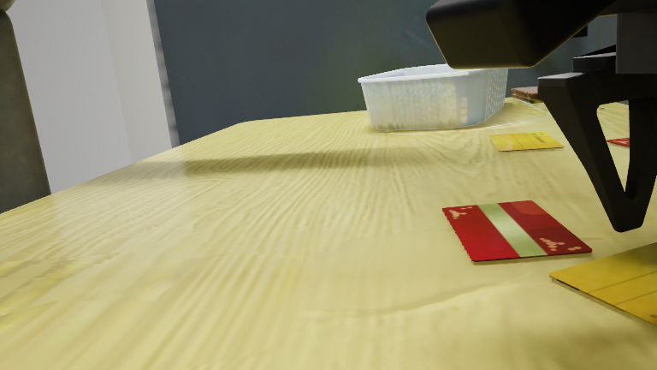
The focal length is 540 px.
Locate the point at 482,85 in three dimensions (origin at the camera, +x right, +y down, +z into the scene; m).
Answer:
(0.179, -0.116, 0.629)

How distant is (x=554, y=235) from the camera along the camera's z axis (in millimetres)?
268

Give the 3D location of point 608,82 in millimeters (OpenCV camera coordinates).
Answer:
(120, -44, 231)

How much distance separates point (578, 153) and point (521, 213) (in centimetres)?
7.3

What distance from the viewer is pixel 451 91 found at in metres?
0.62

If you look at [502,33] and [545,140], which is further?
[545,140]

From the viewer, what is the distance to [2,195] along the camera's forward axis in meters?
0.51

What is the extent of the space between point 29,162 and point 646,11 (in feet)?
1.72

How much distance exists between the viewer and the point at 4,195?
51.3 cm

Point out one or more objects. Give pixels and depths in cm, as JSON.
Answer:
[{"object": "brown wallet", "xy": [528, 96], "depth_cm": 79.9}, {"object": "white storage box", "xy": [396, 91], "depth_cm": 64.7}, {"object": "red credit card", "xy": [531, 224], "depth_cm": 28.7}, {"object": "yellow credit card", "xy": [629, 286], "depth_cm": 20.9}]

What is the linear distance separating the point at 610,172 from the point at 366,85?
456mm

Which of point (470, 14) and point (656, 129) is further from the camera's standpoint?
point (656, 129)

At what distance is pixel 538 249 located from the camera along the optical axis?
0.831 ft

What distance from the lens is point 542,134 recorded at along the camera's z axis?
1.760 feet

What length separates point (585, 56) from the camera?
0.25 meters

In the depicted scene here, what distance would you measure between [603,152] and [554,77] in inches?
1.53

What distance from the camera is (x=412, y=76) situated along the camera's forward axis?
628mm

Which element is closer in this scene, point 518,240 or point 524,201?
point 518,240
